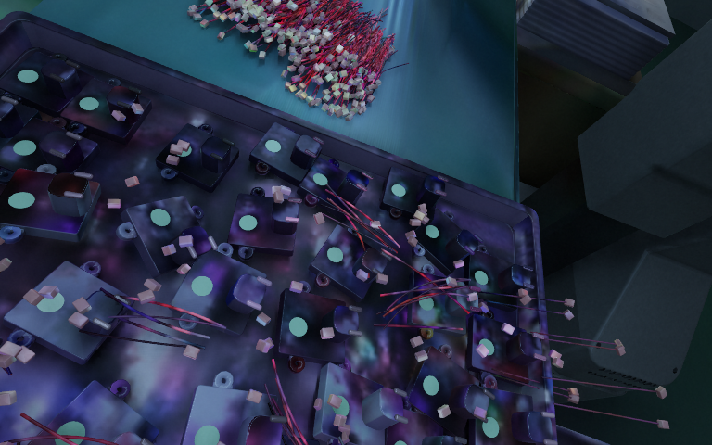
Between the module at (298,347) and the spot at (657,265), the object deeper in the scene is the spot at (657,265).
Comparing how far the spot at (19,388) and the spot at (453,244) are from the camera, the farther is the spot at (453,244).
Checking the spot at (88,402) against the spot at (527,309), the farther from the camera turns out to be the spot at (527,309).
The distance between the camera and the spot at (233,55) comes out to 31.8 cm.
